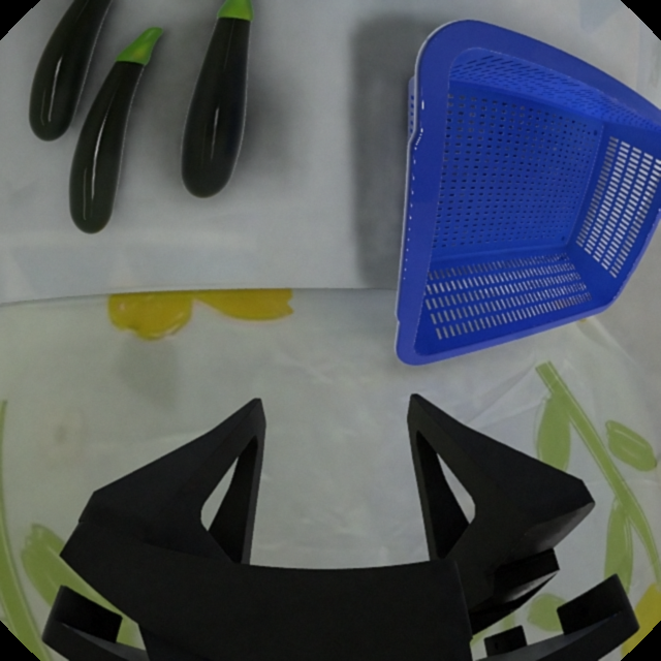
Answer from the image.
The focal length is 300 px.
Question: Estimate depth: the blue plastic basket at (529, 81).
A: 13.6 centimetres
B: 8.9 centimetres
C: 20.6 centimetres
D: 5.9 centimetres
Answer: A

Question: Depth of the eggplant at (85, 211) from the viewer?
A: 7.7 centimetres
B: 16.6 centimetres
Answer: B

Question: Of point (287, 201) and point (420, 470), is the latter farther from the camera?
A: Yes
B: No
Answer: B

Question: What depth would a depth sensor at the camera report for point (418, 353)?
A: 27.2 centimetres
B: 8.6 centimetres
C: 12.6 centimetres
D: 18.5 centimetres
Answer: A

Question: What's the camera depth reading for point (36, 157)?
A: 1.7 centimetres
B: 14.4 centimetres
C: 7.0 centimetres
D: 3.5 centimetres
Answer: B

